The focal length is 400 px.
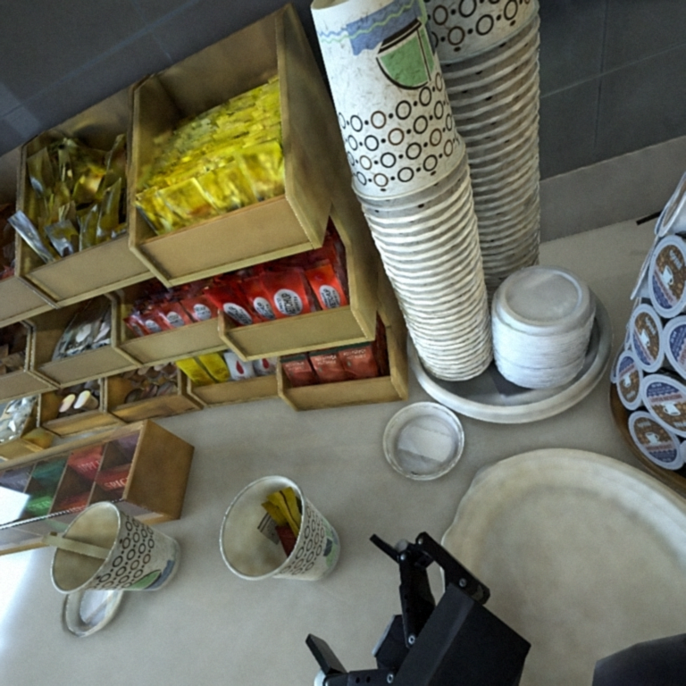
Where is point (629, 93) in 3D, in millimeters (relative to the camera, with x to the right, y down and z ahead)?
(304, -265, 419)

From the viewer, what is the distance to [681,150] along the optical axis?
0.460m

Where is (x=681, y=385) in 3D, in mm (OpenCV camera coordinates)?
(230, 29, 268)

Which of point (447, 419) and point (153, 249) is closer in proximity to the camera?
point (153, 249)

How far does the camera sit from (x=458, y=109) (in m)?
0.294

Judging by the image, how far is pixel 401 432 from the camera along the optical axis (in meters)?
0.480

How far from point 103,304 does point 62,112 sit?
0.265m

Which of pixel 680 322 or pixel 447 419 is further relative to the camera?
pixel 447 419

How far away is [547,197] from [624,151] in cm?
9.0

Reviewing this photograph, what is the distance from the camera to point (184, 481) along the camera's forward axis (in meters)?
0.556

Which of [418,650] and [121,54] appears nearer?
[418,650]

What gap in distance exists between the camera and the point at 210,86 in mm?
398

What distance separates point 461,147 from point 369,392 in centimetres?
30.2

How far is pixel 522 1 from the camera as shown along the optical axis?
25.0cm

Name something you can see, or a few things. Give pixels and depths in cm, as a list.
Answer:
- paper cup (144, 547): 44.2 cm
- hot sauce sachet (304, 377): 52.8 cm
- wooden tiered condiment organizer (87, 419): 68.4 cm

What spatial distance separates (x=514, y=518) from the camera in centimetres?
38.0

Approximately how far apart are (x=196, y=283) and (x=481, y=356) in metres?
0.353

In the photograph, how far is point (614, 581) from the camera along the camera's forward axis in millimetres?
326
